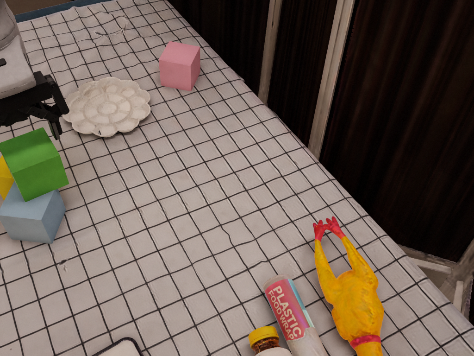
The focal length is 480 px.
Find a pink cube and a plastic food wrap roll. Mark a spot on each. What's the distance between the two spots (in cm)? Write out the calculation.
Pink cube: at (180, 64), depth ≈ 99.0 cm
Plastic food wrap roll: at (290, 310), depth ≈ 68.1 cm
Difference in the image plane ≈ 46.7 cm
Depth difference = 99.0 - 68.1 = 30.9 cm
Straight-line distance = √(difference in the image plane² + depth difference²) = √(46.7² + 30.9²) = 56.0 cm
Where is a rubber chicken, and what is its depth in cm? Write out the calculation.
Location: (361, 322)
Edge pixels: (325, 298), (377, 277)
Apparent size = √((377 - 325)² + (298 - 277)²) = 56 px
True size ≈ 8.2 cm
Depth = focal length · true size / apparent size = 480 · 8.2 / 56 = 70.3 cm
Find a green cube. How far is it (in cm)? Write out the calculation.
Location: (36, 178)
Edge pixels: (22, 134), (47, 192)
Apparent size = √((47 - 22)² + (192 - 134)²) = 63 px
True size ≈ 9.8 cm
Depth = focal length · true size / apparent size = 480 · 9.8 / 63 = 74.7 cm
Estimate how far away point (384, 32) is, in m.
0.906
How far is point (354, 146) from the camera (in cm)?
115.6
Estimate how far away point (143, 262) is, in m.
0.767
